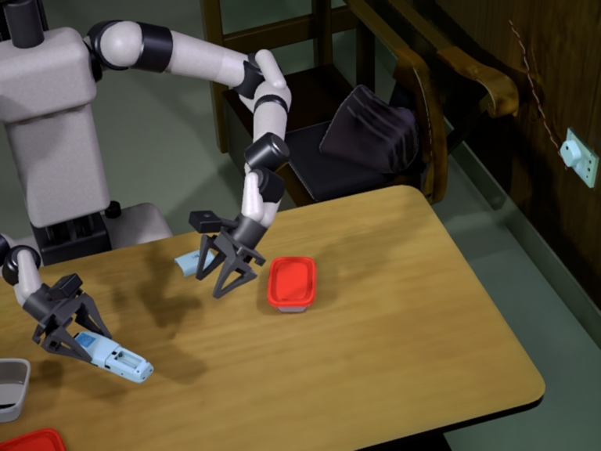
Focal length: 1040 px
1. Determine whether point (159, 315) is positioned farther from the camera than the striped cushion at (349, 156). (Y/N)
N
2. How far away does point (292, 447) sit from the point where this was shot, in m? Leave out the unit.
1.67
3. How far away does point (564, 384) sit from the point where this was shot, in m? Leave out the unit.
2.33
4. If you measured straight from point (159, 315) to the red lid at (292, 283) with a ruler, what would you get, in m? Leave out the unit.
0.25
